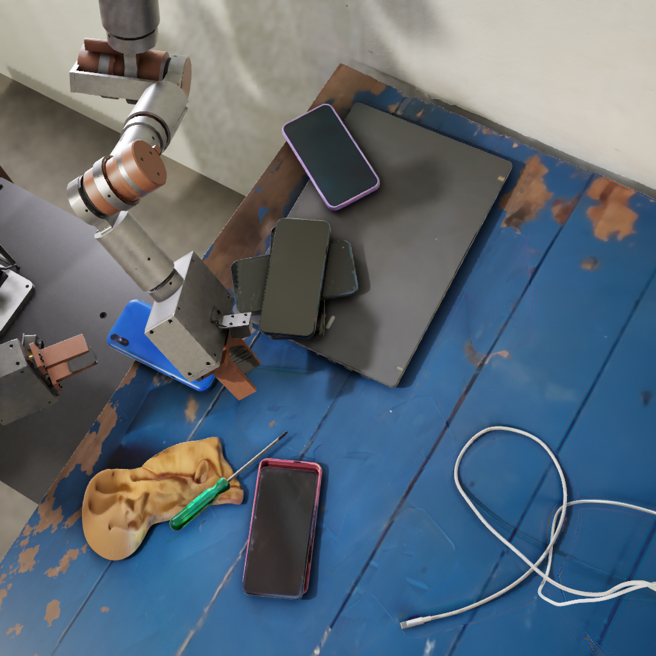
- the surface at (141, 342) depth: 1.45 meters
- camera depth of the green handled screwdriver @ (197, 502): 1.34 meters
- the dark phone screen @ (271, 561) depth (from camera): 1.32 meters
- camera-to-yellow brown cloth @ (135, 508) distance: 1.35 meters
- farther target (the surface at (531, 177), the white charging cable @ (419, 621)): The surface at (531, 177)
- direct distance the white charging cable @ (419, 621)–the dark phone screen @ (271, 561): 0.19 meters
- closest to lens, the surface at (380, 311) or the surface at (230, 156): The surface at (380, 311)
